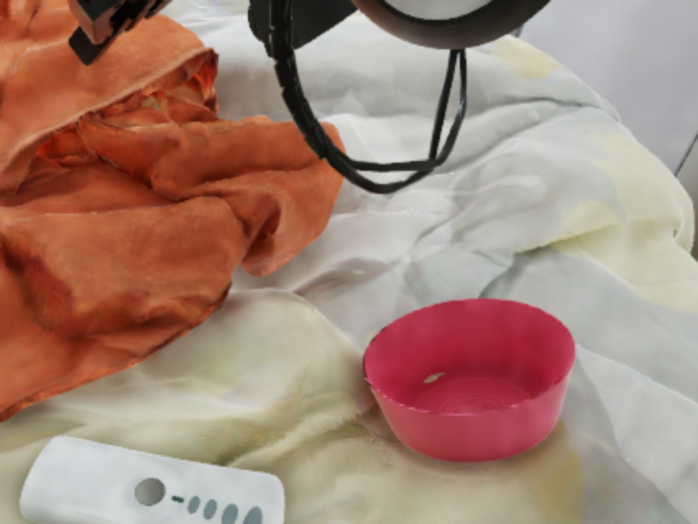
The 3D distance between the pinkish-red bowl at pixel column 495, row 349 and the white remote at pixel column 209, row 503 comes to 23.2 cm.
The white remote at pixel column 209, row 503 lies at roughly 39.9 cm from the camera.
From the look of it, the pinkish-red bowl at pixel column 495, row 349 is 52.8 cm from the camera.
The true width of the pinkish-red bowl at pixel column 495, row 349 is 11.3 cm.
